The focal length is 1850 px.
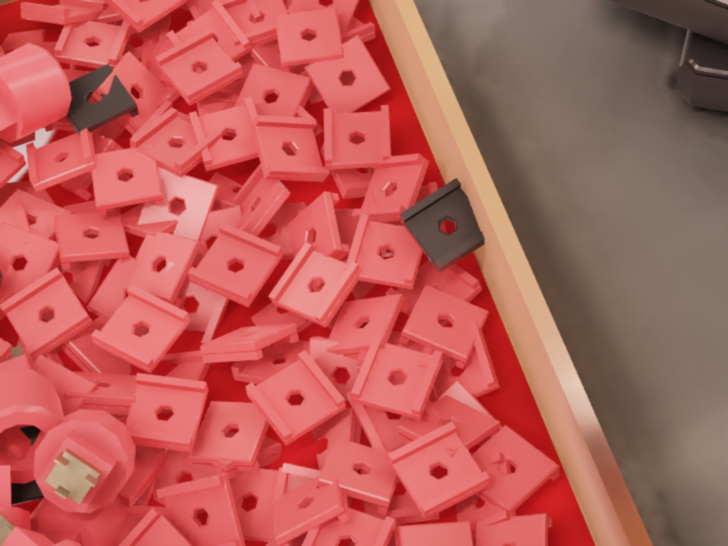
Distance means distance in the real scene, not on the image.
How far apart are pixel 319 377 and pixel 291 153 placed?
0.061m

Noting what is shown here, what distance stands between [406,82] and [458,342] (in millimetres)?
73

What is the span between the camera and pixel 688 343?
36.8cm

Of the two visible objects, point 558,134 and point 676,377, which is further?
point 558,134

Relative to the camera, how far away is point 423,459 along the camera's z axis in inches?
13.40

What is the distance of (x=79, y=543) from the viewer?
0.321 meters

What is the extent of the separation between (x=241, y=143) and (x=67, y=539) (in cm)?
10.2

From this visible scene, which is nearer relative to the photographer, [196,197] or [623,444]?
[623,444]

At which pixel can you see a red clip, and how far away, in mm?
(316, 48), 396 mm

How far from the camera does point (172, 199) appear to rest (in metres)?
0.381

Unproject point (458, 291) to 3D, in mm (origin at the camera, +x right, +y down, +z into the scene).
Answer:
(19, 4, 368)

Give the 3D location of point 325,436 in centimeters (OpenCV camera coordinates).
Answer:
(-0.7, 3.1, 35.4)

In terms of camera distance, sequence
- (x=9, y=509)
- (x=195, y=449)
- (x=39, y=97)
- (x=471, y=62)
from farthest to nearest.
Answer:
1. (x=471, y=62)
2. (x=39, y=97)
3. (x=195, y=449)
4. (x=9, y=509)

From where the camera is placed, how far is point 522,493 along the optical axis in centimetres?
33.8

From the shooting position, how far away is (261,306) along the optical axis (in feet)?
1.226

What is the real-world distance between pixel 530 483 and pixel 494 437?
0.012 m

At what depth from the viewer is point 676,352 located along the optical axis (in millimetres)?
367

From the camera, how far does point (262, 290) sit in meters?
0.376
